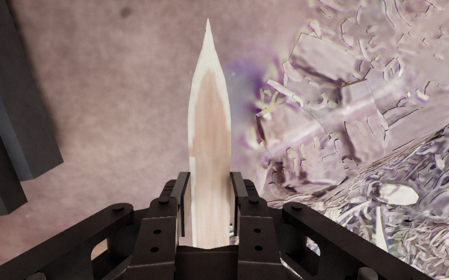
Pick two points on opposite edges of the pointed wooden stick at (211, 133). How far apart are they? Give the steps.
Physical size ≈ 2.5 cm
Endpoints: (188, 133), (230, 133)
Apparent size = 230 - 188 = 42 px
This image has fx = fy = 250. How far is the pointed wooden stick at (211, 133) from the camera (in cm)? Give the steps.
Depth = focal length * physical size / apparent size = 250 * 2.5 / 42 = 14.9 cm
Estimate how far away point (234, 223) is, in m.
0.125
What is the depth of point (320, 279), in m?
0.093
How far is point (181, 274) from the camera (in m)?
0.072
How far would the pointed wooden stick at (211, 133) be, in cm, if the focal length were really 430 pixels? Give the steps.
Depth = focal length * physical size / apparent size = 430 * 2.5 / 42 = 25.6 cm
